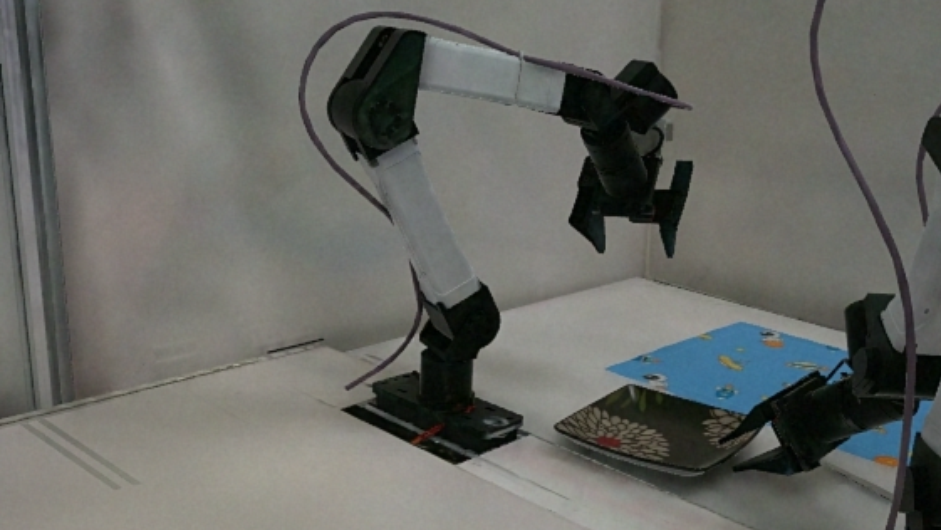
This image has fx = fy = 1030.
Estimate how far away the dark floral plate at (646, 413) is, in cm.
122.7
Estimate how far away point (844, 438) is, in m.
1.10
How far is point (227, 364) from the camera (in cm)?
136.6
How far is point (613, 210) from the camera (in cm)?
128.8
